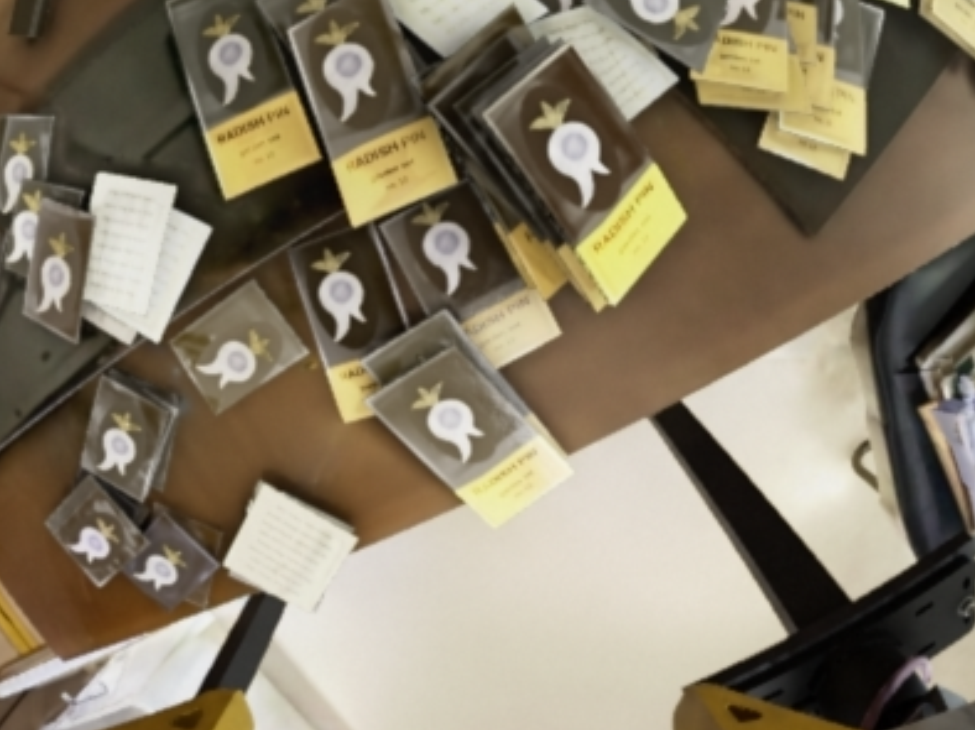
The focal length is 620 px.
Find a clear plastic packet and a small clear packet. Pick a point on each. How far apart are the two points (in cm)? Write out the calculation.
Clear plastic packet: at (226, 352), depth ≈ 27.5 cm
Small clear packet: at (112, 426), depth ≈ 28.3 cm
Offset in the image plane ≈ 7.6 cm
Depth offset = 28.3 - 27.5 = 0.8 cm
Distance = √(offset in the image plane² + depth offset²) = √(7.6² + 0.8²) = 7.6 cm
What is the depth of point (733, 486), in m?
0.517
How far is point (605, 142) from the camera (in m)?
0.208
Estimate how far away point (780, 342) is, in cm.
26.2
